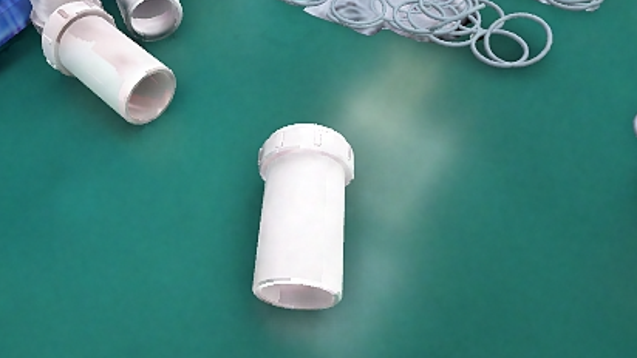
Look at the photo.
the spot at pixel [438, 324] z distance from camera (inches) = 5.9
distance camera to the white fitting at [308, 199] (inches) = 5.6
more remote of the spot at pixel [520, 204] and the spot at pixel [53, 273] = spot at pixel [520, 204]
